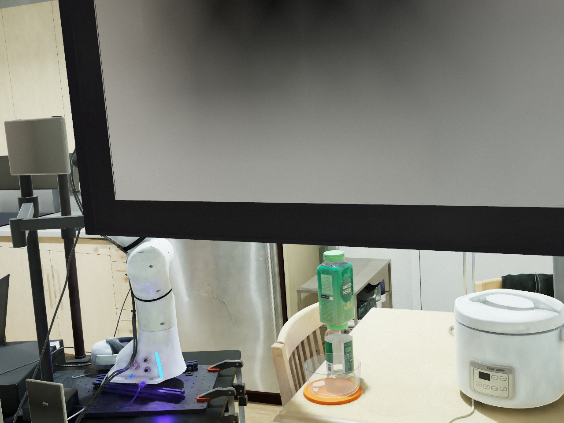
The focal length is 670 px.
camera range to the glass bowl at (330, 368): 1.85 m
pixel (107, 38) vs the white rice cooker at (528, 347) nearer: Pixel (107, 38)
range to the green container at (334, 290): 1.82 m
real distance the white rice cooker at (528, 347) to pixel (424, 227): 1.00 m
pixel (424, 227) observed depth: 0.71 m
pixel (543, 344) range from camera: 1.56 m
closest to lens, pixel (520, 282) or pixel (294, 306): Pixel (520, 282)
